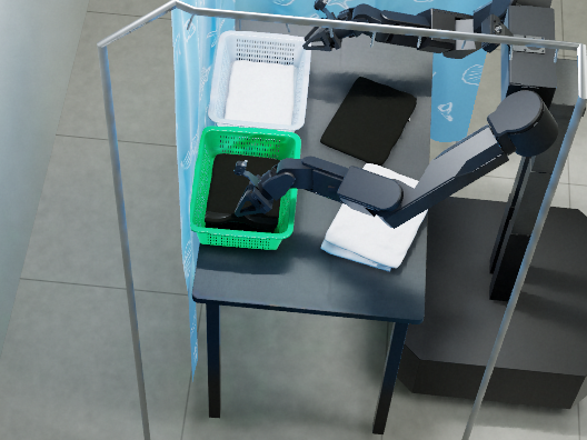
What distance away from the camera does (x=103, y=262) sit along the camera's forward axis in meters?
4.248

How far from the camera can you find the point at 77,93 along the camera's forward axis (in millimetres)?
4655

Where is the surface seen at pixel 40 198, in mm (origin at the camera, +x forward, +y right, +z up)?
(4385, -855, 73)

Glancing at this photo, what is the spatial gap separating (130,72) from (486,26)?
6.341 ft

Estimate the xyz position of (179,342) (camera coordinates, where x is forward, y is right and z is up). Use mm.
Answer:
(4088, -359, -387)

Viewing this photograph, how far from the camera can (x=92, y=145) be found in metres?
4.525

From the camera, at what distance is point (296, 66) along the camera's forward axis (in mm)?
3766

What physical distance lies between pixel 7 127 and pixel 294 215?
3.327 feet

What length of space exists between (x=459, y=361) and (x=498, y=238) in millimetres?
385

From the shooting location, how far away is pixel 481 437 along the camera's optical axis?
3.945m

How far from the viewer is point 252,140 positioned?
11.886ft

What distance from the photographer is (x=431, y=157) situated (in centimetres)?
455.7

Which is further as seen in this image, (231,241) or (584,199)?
(584,199)

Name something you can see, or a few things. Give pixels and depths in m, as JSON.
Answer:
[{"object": "white plastic basket", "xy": [302, 72], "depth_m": 3.645}, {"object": "green plastic basket", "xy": [290, 146], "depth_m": 3.518}]

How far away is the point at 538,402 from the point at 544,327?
24.3 cm

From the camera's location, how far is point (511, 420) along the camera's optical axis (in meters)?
3.981

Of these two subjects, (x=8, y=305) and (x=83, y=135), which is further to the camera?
(x=83, y=135)

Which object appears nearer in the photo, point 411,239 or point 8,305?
point 411,239
